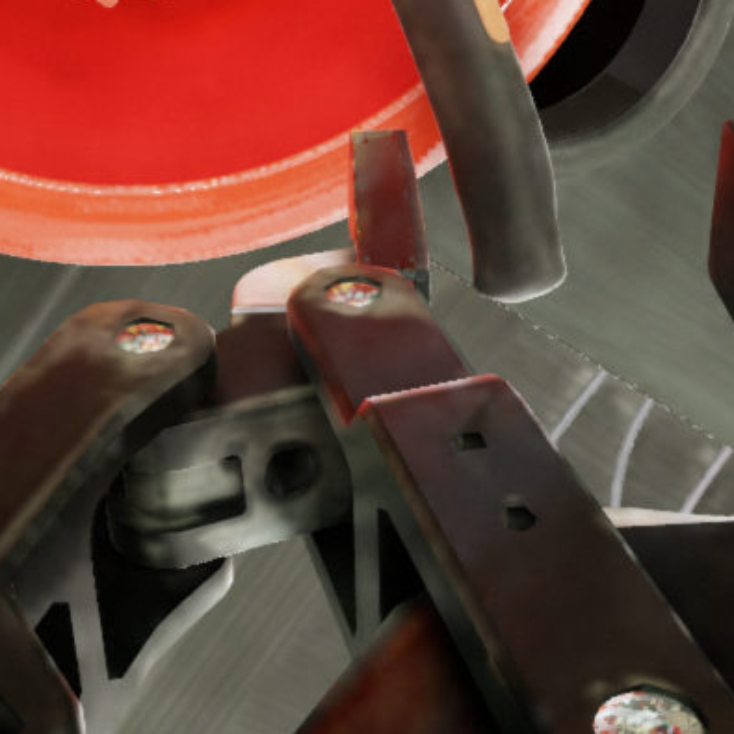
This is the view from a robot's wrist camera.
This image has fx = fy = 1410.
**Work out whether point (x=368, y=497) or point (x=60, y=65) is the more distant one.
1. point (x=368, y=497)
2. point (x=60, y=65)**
2

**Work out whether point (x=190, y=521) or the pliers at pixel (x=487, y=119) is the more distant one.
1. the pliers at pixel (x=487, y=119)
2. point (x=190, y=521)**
1

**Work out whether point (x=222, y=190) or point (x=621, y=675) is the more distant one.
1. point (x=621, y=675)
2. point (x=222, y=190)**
2

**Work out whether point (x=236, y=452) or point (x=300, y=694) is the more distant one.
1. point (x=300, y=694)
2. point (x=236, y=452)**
1

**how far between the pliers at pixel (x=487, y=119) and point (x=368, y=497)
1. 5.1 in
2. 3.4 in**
1

